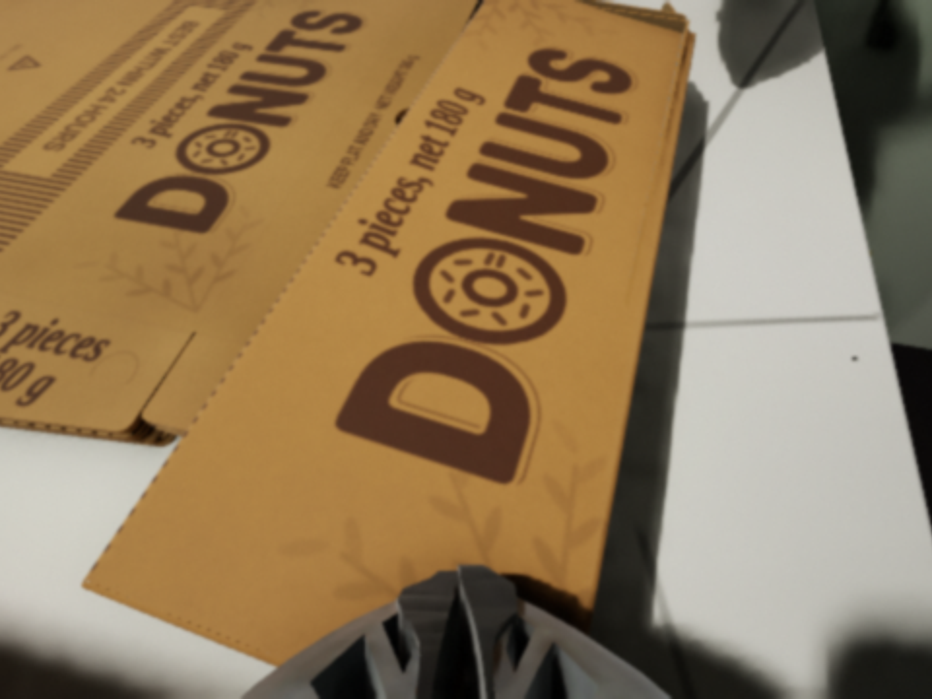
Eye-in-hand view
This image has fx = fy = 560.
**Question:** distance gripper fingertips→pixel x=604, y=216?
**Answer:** 12 cm.

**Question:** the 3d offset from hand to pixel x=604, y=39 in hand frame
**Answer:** 6 cm to the right, then 16 cm up, then 16 cm forward.

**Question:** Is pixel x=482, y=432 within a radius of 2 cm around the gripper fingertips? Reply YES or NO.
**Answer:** NO.

